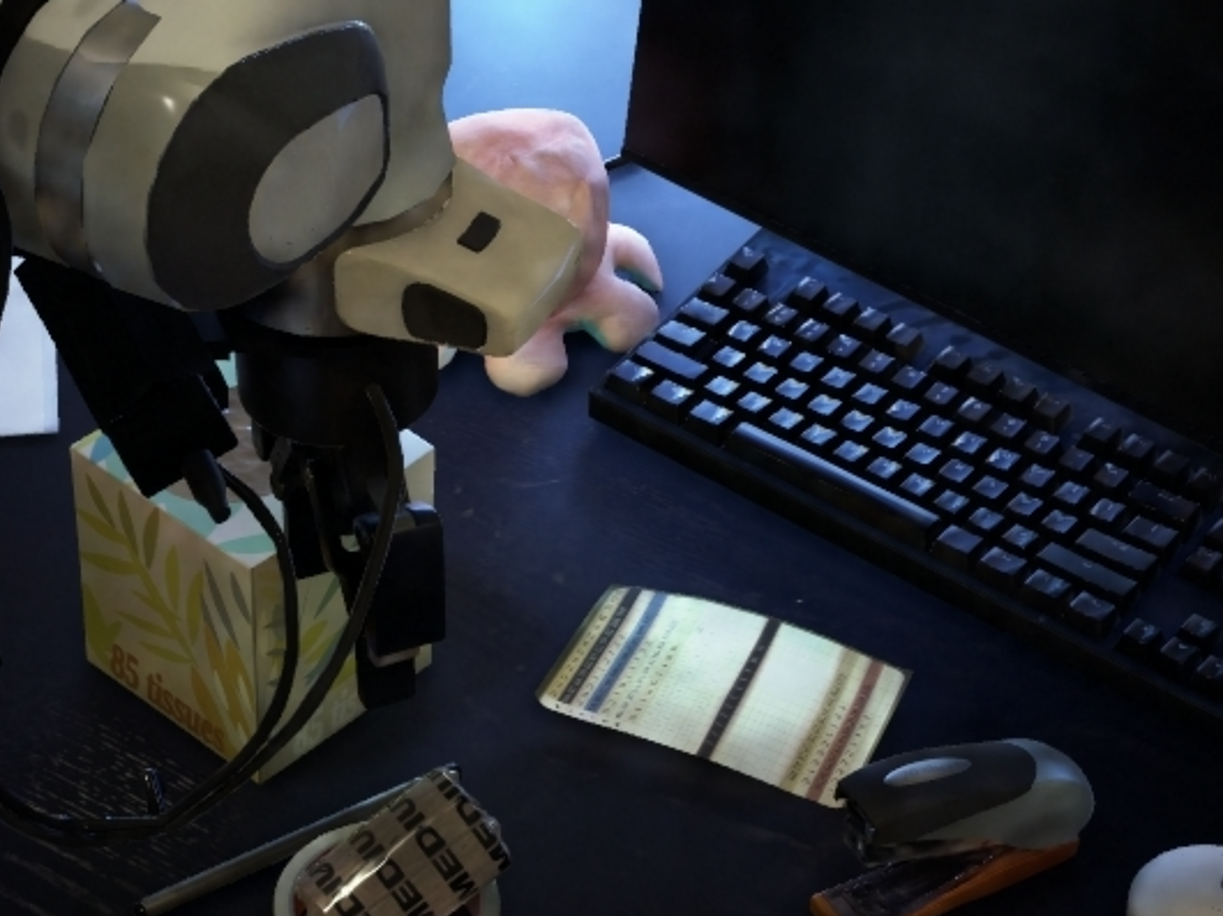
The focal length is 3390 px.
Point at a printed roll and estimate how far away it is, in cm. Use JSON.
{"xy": [446, 864], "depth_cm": 137.8}
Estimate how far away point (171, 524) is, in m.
1.428
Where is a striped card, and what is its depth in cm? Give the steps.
Location: (776, 714)
Edges: (574, 632), (879, 739)
Size in pixels = sqrt((879 - 574)^2 + (739 - 632)^2) = 323 px
Physical size: about 14.9 cm
Depth = focal length * physical size / size in pixels = 3390 * 14.9 / 323 = 156.4 cm
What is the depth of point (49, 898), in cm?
142.9
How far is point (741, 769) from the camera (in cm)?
150.2
